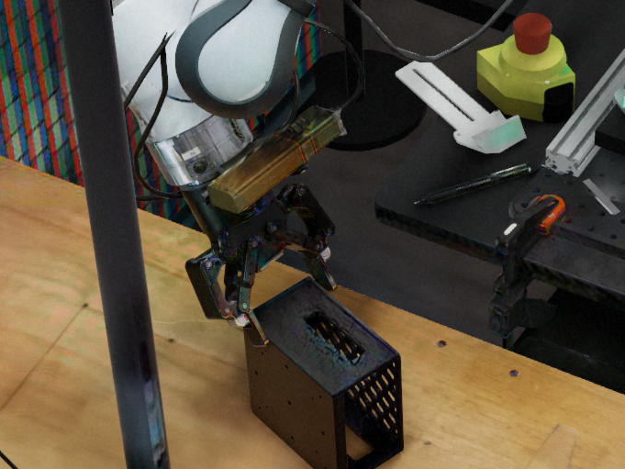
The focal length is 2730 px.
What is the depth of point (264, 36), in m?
2.28
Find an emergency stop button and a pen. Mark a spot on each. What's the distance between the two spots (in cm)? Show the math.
Emergency stop button: at (510, 81), depth ≈ 286.6 cm
Pen: at (466, 188), depth ≈ 281.6 cm
Difference in the image plane ≈ 12.6 cm
Depth difference = 286.6 - 281.6 = 5.0 cm
Straight-line distance = √(difference in the image plane² + depth difference²) = √(12.6² + 5.0²) = 13.6 cm
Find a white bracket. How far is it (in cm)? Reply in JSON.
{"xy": [489, 133], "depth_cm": 283.8}
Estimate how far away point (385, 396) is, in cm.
252.2
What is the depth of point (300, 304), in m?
2.51
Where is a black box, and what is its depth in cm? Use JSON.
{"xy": [285, 390], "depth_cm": 250.8}
